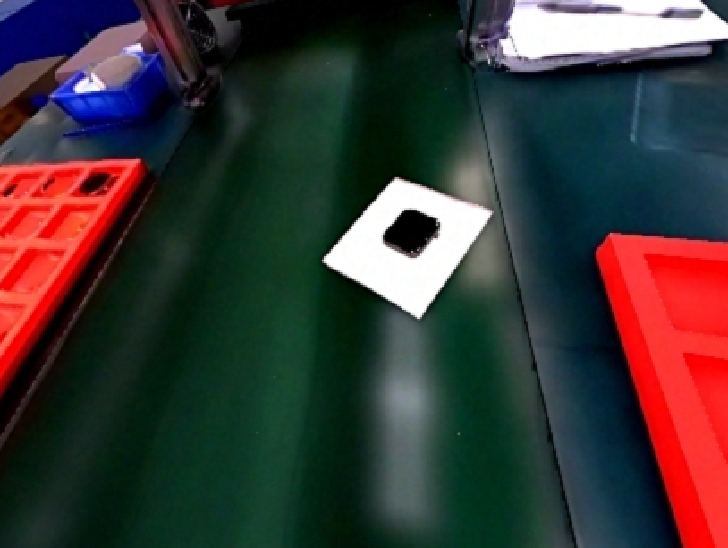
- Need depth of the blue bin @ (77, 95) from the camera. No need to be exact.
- around 16 inches
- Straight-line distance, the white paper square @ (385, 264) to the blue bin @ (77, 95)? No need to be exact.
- around 22 inches
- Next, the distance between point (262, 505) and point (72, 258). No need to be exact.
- around 11 inches
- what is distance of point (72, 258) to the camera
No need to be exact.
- around 11 inches
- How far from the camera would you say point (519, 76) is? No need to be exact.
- around 17 inches
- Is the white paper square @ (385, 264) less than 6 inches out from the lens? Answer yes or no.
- no
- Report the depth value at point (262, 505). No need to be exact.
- around 9 inches
